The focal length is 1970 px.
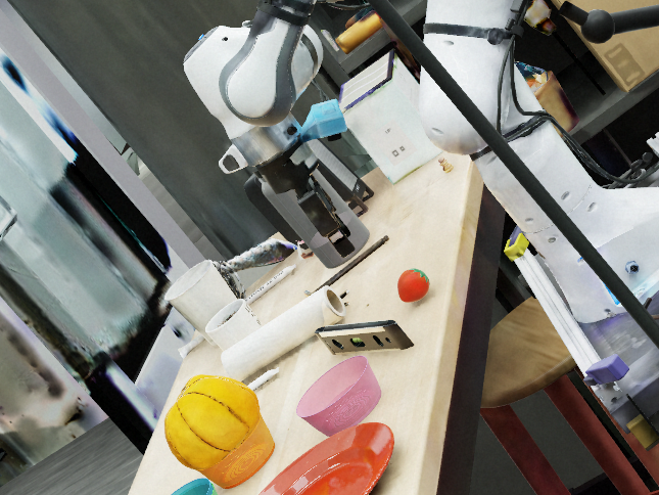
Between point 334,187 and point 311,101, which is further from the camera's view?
point 311,101

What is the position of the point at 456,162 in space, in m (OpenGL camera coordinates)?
(0.207, 0.139, -3.216)

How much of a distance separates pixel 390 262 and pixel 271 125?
22.10 inches

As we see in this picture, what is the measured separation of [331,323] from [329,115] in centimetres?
43.6

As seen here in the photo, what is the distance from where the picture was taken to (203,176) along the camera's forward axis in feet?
12.447

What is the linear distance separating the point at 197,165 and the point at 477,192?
840mm

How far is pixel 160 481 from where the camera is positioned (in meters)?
2.902

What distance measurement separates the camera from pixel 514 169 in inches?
45.65

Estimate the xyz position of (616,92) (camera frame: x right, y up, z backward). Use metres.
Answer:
(0.555, 0.299, -3.815)

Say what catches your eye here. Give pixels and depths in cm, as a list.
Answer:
- small red toy (416, 283): 277.3 cm
- pink bowl (328, 400): 266.2 cm
- plush pumpkin (215, 409): 262.4 cm
- red plate (329, 478): 248.1 cm

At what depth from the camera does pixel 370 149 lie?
3.314m

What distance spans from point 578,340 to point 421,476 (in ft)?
0.870

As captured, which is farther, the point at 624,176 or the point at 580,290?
the point at 624,176

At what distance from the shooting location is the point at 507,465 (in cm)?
402.2

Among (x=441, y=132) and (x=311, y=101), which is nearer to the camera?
(x=441, y=132)

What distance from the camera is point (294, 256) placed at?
338.7 cm

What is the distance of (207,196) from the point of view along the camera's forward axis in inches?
149.93

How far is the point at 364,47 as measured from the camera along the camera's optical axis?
3721 millimetres
